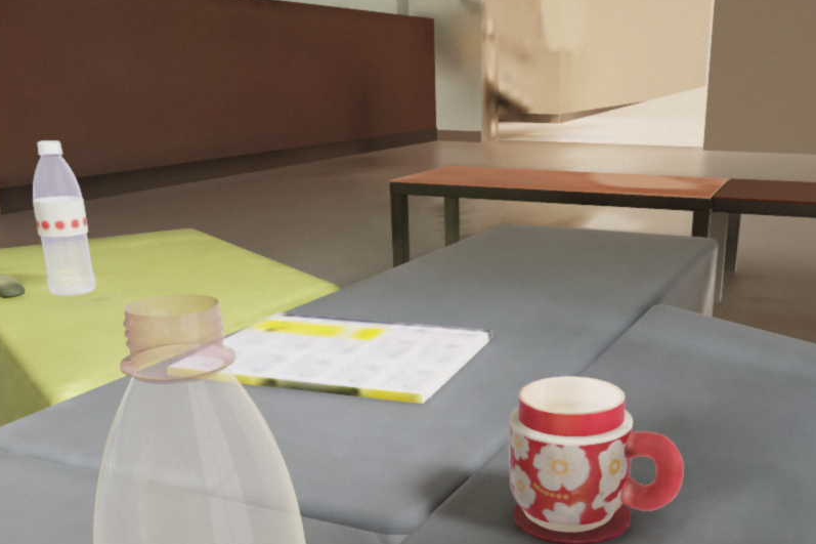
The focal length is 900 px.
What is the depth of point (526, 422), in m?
0.642
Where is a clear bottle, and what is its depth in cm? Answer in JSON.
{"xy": [66, 265], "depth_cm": 129.9}
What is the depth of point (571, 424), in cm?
62.3
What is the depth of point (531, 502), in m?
0.648
